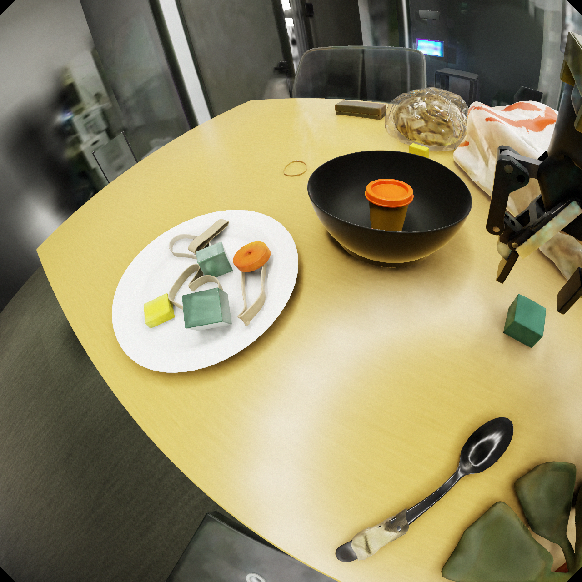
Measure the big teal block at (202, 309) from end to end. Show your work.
True size ~ 4.4 cm
Opposite edges: (183, 313), (229, 305)
Size in pixels = sqrt((229 - 183)**2 + (313 - 305)**2) = 47 px
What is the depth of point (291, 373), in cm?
22.1
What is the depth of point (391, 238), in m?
0.210
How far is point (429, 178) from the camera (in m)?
0.290
